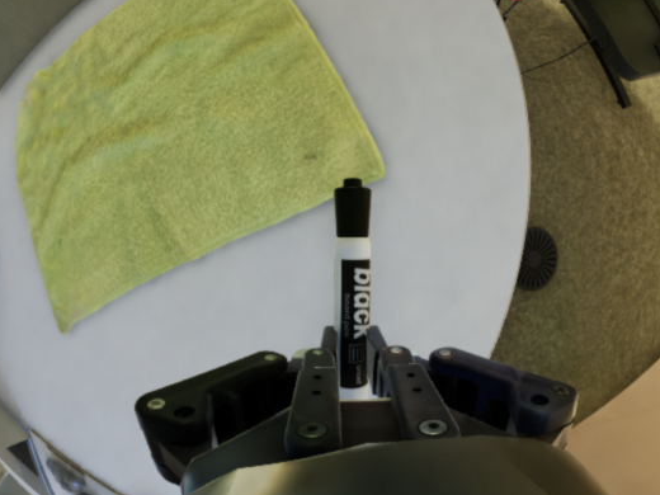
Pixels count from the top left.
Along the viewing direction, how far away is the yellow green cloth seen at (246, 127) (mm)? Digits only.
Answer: 208
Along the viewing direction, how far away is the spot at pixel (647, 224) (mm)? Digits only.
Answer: 847
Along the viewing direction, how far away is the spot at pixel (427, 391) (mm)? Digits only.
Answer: 71
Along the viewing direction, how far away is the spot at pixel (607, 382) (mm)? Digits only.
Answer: 895
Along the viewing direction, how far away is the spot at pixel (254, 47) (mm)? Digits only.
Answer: 200
